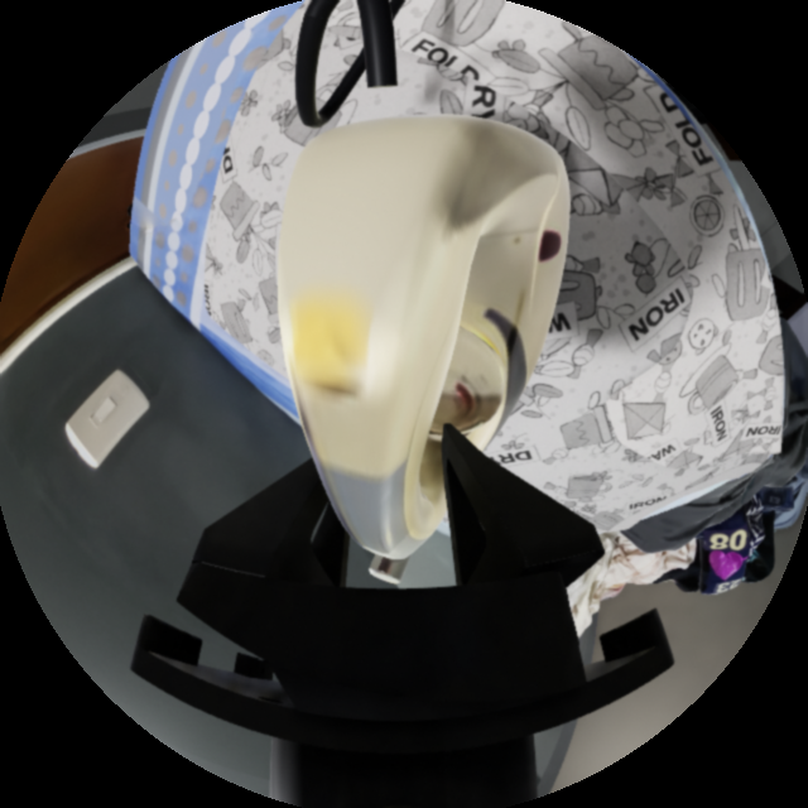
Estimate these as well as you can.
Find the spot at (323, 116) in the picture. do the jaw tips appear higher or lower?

lower

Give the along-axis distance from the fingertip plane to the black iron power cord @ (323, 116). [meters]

0.017

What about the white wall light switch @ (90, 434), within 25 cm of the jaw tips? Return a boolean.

false

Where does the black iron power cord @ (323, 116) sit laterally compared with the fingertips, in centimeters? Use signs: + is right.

-2.5

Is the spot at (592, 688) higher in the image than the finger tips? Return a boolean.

false

